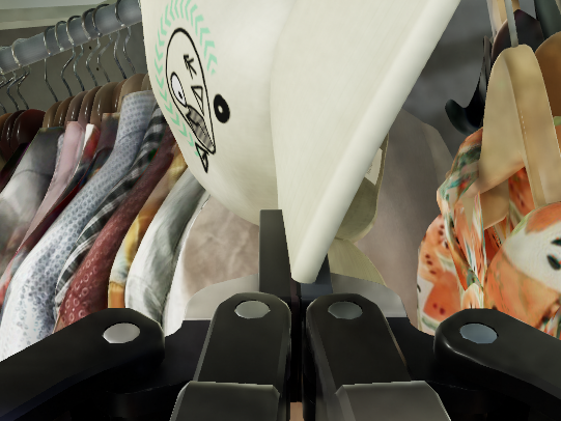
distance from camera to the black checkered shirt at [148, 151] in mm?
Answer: around 562mm
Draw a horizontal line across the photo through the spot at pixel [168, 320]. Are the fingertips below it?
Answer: no
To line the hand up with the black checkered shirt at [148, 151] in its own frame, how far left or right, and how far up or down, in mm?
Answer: left 106mm, then down 118mm
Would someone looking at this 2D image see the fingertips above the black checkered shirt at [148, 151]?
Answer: no
